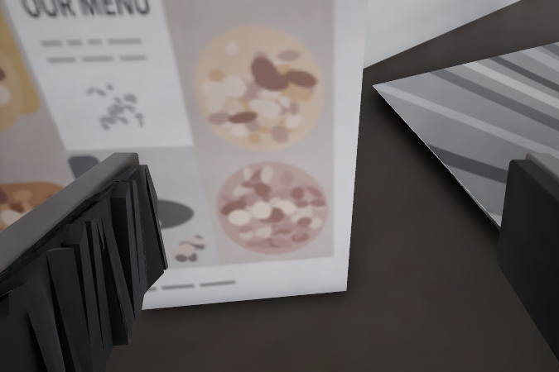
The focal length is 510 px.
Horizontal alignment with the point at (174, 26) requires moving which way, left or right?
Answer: Left, I think.
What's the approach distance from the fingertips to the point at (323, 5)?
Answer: It's 6.2 cm.
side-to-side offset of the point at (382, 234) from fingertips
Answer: My estimate is 2.7 cm to the right.
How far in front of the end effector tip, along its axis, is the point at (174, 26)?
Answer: 6.3 cm or so.
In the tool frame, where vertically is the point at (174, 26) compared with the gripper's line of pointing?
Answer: That's 2.5 cm up, gripper frame.
